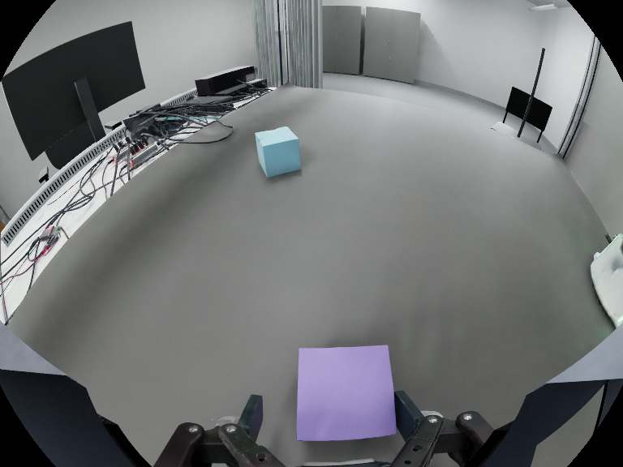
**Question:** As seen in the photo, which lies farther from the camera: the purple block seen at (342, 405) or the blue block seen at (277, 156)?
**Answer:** The blue block

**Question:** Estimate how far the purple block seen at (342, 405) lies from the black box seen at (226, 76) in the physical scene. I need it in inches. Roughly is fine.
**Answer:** Approximately 40 inches

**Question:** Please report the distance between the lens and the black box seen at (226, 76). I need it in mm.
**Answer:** Approximately 743 millimeters

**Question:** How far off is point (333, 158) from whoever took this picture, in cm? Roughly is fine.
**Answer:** Approximately 42 centimeters

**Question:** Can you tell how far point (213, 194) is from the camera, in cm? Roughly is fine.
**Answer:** Approximately 36 centimeters

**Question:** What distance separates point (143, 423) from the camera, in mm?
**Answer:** Approximately 132 millimeters

